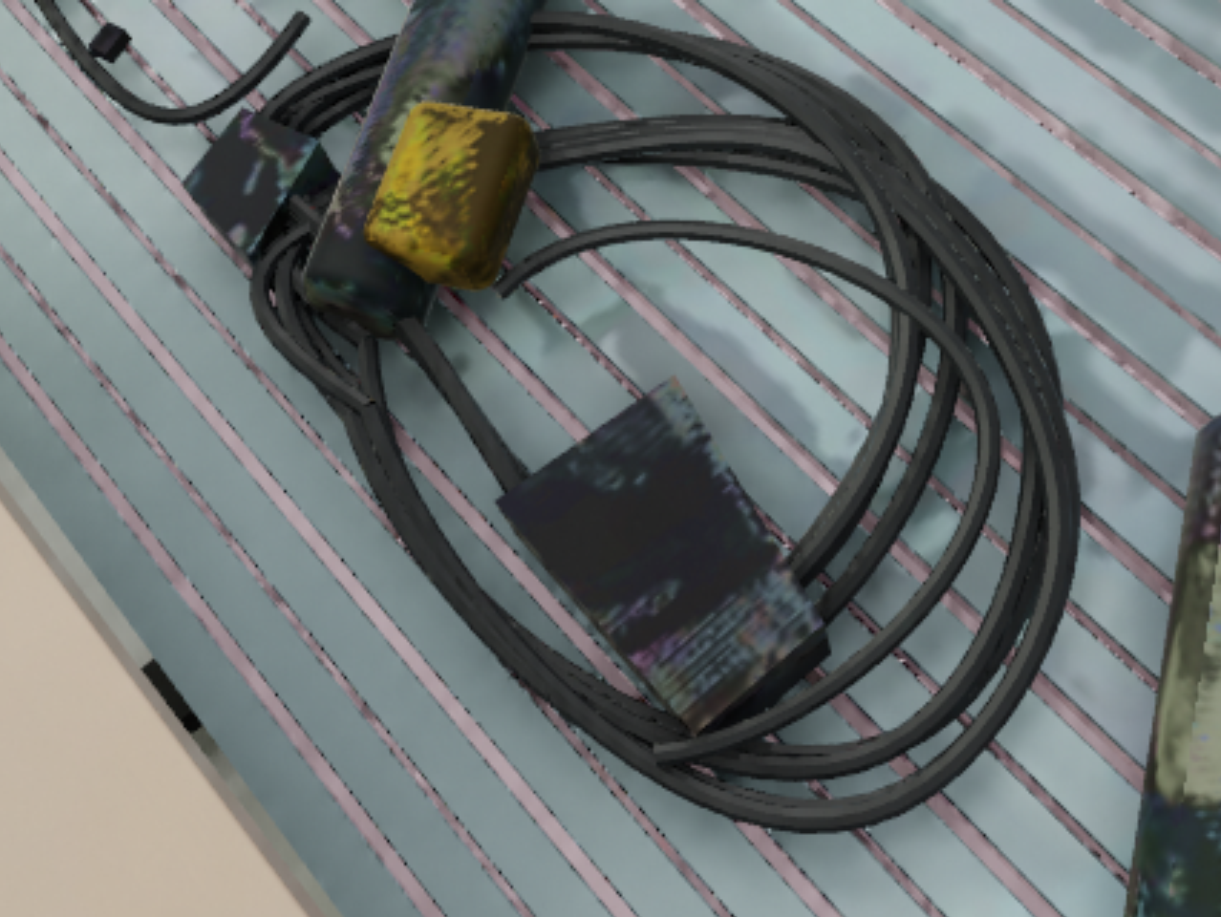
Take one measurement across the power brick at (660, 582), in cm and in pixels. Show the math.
Physical size ≈ 5.2 cm
Endpoints: (596, 628), (759, 514)
Size in the image = √((759 − 596)² + (628 − 514)²) = 199 px
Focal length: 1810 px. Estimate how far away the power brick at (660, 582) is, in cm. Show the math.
Distance = focal length × physical size / size in the image = 1810 × 5.2 / 199 = 47.3 cm
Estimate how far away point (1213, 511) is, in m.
0.430
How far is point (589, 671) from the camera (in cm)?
50.2
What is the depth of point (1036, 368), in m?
0.475
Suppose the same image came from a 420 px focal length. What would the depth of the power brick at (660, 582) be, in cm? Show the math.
Distance = focal length × physical size / size in the image = 420 × 5.2 / 199 = 11.0 cm
